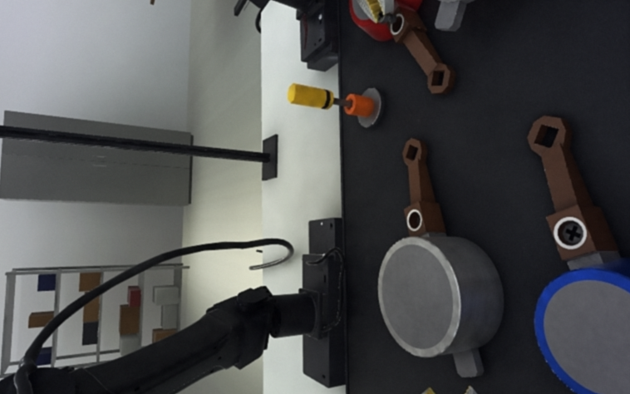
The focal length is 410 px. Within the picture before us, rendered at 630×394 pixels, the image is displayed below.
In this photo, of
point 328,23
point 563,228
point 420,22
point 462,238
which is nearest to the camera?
point 563,228

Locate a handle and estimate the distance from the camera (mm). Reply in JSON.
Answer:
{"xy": [569, 186], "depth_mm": 319}

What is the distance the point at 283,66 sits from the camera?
925mm

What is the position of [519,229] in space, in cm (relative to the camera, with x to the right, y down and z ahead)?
(19.0, 3.0, 37.8)

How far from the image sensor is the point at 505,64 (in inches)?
15.72

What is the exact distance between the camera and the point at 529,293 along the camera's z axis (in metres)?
0.367

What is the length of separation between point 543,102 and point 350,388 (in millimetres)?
465

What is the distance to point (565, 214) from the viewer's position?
30.9cm

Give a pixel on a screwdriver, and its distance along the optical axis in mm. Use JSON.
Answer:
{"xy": [324, 96], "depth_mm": 534}

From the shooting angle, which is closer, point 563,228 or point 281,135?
point 563,228

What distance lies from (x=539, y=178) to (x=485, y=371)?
7.73 inches

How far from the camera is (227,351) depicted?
49.9 cm

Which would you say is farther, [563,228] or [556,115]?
[556,115]

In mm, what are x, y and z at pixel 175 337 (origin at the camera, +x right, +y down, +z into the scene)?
(-163, 164, 476)

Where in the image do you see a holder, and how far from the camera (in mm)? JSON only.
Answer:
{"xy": [368, 112], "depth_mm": 571}

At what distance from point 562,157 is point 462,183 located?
0.117 m

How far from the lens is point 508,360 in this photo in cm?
38.2

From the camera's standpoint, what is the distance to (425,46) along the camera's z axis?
47.3 centimetres

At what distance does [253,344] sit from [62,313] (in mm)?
227

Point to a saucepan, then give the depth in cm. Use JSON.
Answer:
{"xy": [456, 317], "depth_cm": 36.1}

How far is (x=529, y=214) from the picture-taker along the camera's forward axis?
0.370m
